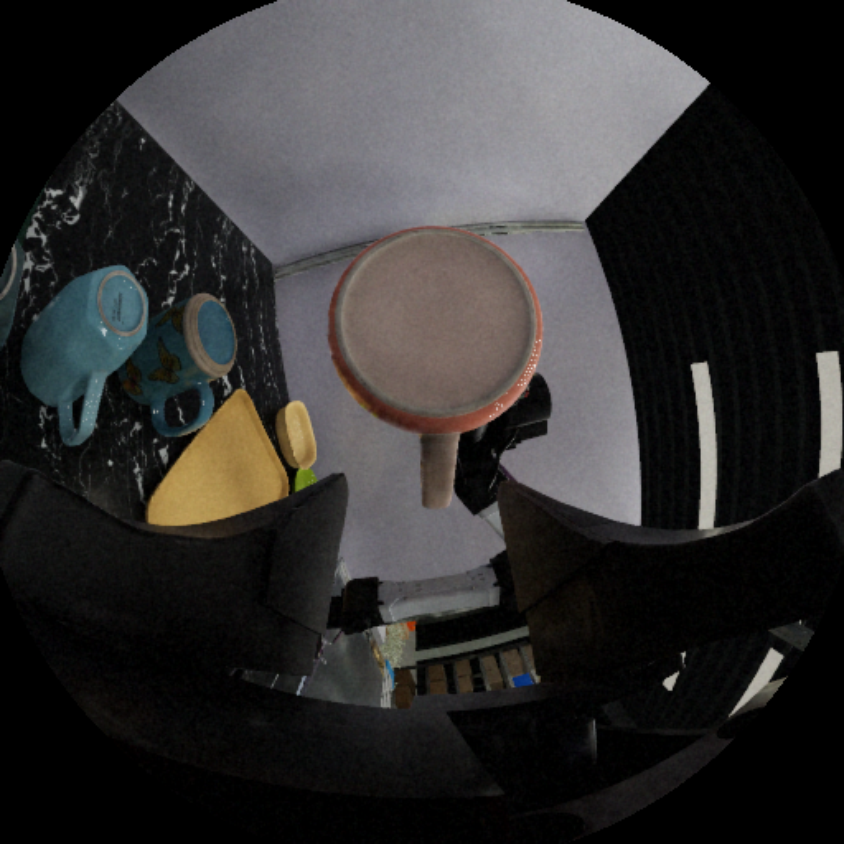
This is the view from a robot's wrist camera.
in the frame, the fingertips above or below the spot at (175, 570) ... above
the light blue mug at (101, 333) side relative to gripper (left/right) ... left
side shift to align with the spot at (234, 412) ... 29.6 centimeters left
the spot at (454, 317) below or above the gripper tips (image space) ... above
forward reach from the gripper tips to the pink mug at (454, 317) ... 2.7 centimeters
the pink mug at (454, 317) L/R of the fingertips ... right
